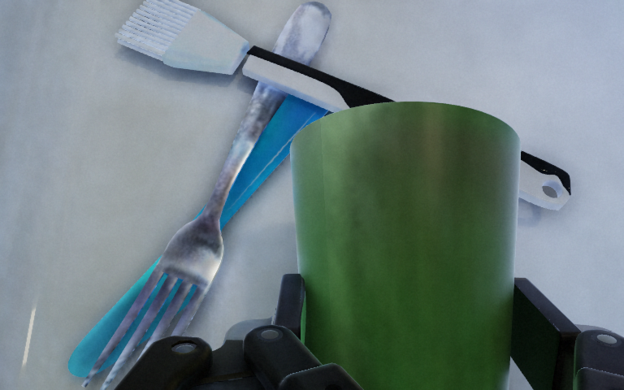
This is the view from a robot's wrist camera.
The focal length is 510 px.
Can you tell me which is farther away, the pastry brush at (196, 40) or the point at (315, 320)?
[A] the point at (315, 320)
[B] the pastry brush at (196, 40)
Answer: B
If you measured straight from the fork at (194, 245) to the point at (74, 75) with a ruler, what would you get?
[A] 11 cm
[B] 22 cm
Answer: A
Give the depth of the point at (585, 304) relative to the camera.
[A] 5 cm
[B] 22 cm
[C] 8 cm
[D] 14 cm
Answer: B
Please determine whether the point at (74, 75) is closer to the camera than the fork at (194, 245).
[A] No
[B] Yes
Answer: A
What depth does the camera see the point at (502, 140) at?
[A] 4 cm
[B] 15 cm
[C] 8 cm
Answer: B
camera to the point at (602, 366) distance pls
[A] 11 cm
[B] 18 cm
Answer: A
